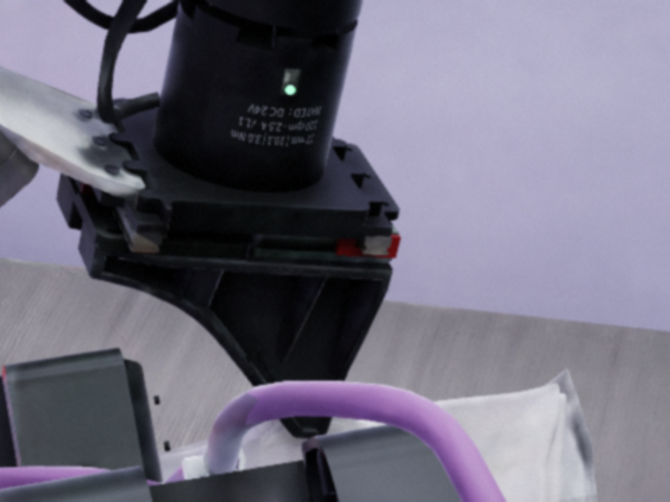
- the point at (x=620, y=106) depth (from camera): 4.1 ft.
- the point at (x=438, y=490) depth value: 1.7 ft.
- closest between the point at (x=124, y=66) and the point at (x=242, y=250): The point at (x=242, y=250).
